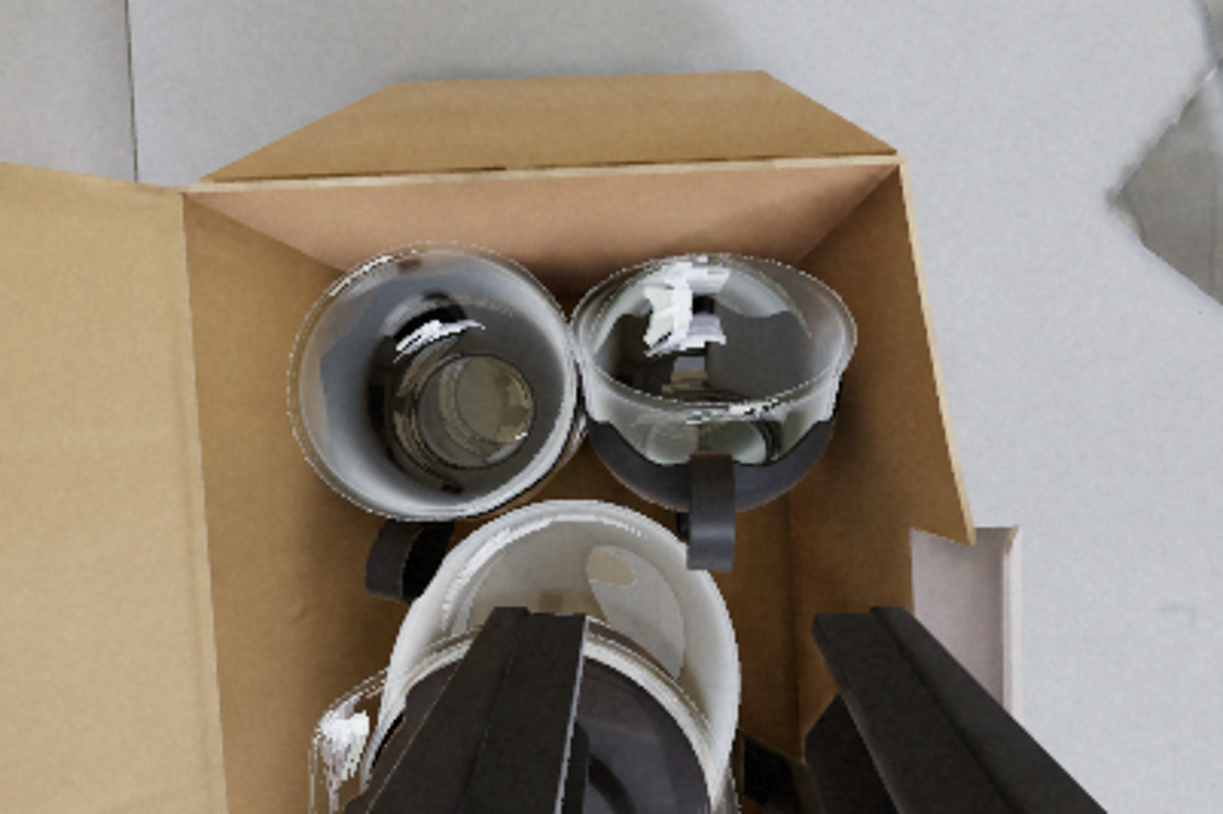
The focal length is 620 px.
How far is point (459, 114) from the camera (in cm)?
18.0
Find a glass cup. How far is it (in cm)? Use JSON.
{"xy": [443, 434], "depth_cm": 20.4}
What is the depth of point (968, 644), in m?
0.143
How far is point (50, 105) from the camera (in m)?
0.219
